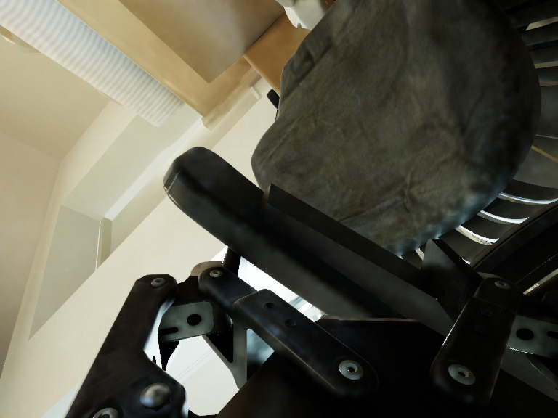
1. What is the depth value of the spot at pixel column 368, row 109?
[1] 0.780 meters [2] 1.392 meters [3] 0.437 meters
3
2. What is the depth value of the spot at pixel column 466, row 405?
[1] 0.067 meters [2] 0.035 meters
1
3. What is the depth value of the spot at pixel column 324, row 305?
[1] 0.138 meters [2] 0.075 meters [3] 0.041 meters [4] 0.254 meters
1
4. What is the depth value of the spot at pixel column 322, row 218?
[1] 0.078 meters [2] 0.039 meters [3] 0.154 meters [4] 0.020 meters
3
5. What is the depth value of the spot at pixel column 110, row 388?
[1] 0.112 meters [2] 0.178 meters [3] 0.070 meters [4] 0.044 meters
3
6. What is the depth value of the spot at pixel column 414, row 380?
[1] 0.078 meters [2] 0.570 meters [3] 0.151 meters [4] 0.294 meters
1
